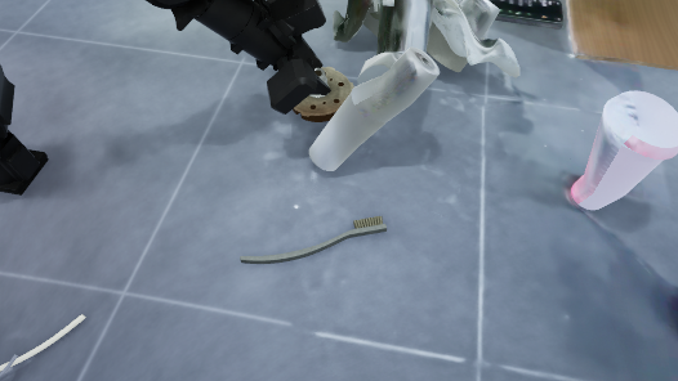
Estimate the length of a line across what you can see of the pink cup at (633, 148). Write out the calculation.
Actual span ≈ 13.4 cm
Opposite edges: (612, 202), (655, 95)
Span in the image = √((655 - 612)² + (202 - 95)²) = 115 px
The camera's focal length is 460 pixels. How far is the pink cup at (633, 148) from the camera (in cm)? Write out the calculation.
Distance = focal length × actual span / span in the image = 460 × 13.4 / 115 = 53.6 cm
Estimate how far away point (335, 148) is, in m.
0.583
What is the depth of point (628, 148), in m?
0.474
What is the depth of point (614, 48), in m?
0.785
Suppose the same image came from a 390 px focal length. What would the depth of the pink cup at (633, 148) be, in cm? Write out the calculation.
Distance = focal length × actual span / span in the image = 390 × 13.4 / 115 = 45.4 cm
